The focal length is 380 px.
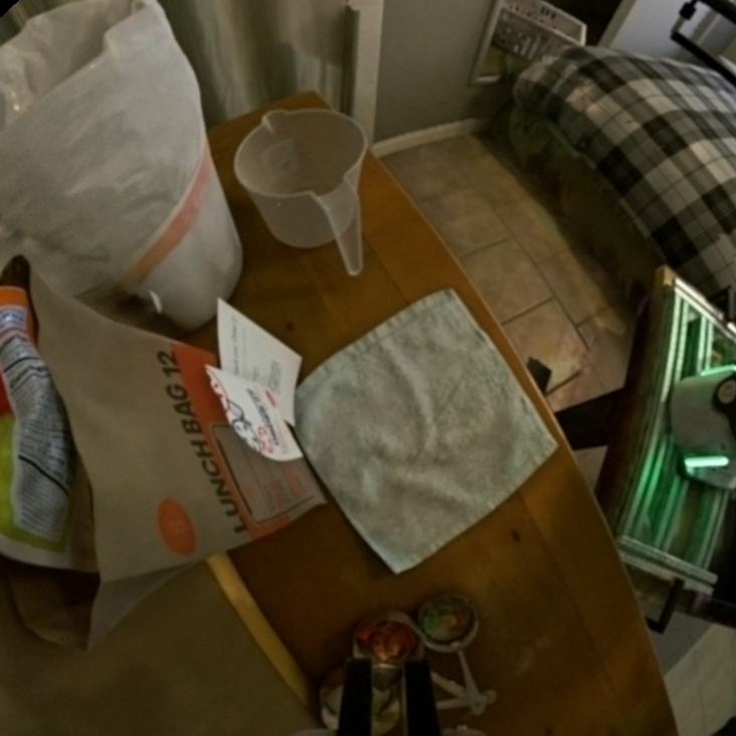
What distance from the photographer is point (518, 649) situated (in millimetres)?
320

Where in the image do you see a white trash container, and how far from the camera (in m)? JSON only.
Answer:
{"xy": [86, 131], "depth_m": 0.125}

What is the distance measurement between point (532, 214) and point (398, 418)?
151.6 centimetres

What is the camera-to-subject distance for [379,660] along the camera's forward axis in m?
0.304

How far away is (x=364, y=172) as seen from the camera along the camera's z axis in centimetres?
47.3

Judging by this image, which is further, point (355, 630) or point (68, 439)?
point (355, 630)

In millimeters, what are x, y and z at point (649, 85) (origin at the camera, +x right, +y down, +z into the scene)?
(961, -1060, 846)

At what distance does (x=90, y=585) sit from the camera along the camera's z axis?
5.28 inches

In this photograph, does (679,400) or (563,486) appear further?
(679,400)

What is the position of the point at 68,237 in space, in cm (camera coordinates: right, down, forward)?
(-17.2, -8.1, 16.7)

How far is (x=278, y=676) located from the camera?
0.272 meters

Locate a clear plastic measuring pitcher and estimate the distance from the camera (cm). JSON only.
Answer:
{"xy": [313, 209], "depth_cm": 35.0}

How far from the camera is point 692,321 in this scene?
1.722ft

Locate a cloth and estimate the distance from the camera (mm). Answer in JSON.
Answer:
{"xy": [417, 402], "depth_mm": 386}

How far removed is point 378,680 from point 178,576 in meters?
0.251

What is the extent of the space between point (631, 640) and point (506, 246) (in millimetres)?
1437

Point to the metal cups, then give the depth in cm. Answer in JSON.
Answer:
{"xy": [441, 637], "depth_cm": 32.0}

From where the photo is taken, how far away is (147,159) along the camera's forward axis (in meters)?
0.180

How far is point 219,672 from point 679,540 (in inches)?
26.69

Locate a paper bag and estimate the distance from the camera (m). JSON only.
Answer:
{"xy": [179, 471], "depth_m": 0.165}

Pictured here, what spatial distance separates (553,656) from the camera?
1.037ft

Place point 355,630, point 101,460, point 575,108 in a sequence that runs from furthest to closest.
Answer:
point 575,108, point 355,630, point 101,460
